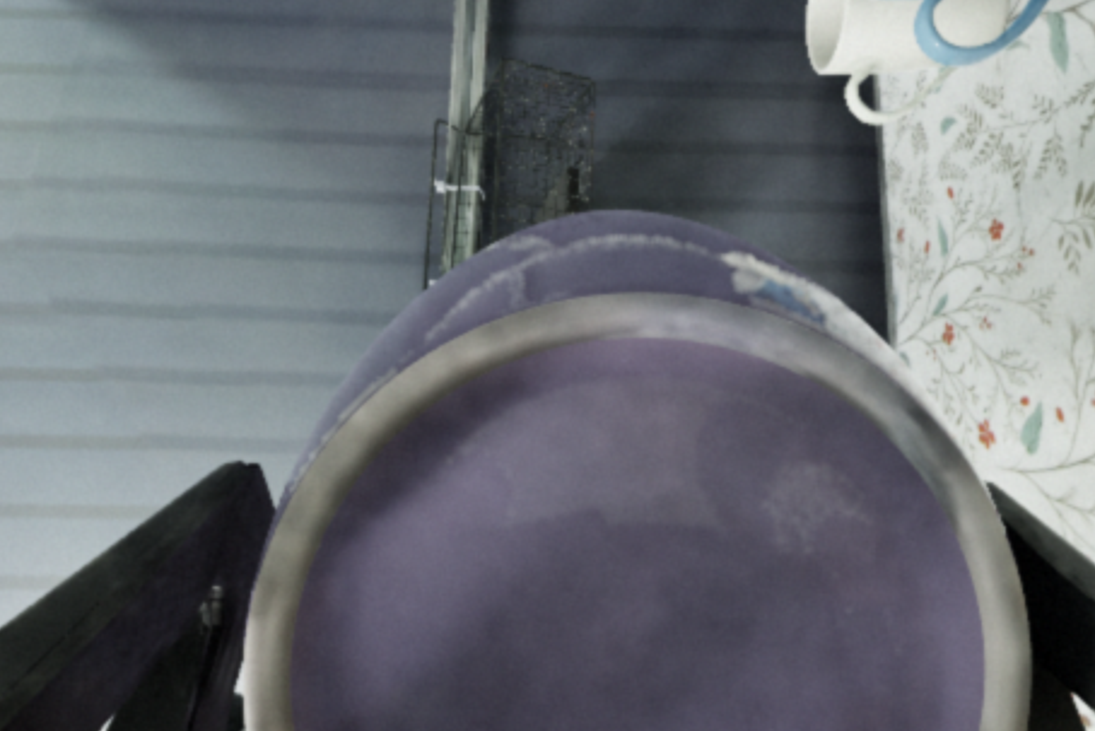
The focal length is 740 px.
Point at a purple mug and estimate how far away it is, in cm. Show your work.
Location: (633, 580)
Endpoints: (253, 581), (1019, 581)
Size in pixels = 1019 - 253 = 766 px
Physical size ~ 7.0 cm
Distance from the camera = focal length * physical size / size in pixels = 740 * 7.0 / 766 = 6.8 cm
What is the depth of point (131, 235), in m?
0.679
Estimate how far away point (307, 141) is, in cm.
70.3
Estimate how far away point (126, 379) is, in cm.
65.5
